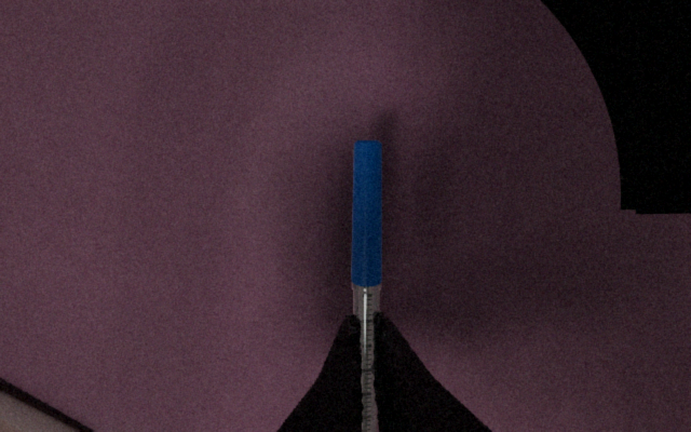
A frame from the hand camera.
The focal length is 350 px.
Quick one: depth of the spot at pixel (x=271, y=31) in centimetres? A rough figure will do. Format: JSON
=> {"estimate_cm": 11}
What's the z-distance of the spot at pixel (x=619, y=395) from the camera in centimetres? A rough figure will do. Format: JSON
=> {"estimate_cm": 14}
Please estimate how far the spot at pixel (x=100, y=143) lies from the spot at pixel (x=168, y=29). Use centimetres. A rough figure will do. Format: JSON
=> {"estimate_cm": 4}
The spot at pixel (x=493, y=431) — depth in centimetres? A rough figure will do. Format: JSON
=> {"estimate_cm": 14}
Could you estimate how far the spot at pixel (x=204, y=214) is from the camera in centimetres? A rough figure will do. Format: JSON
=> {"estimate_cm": 12}
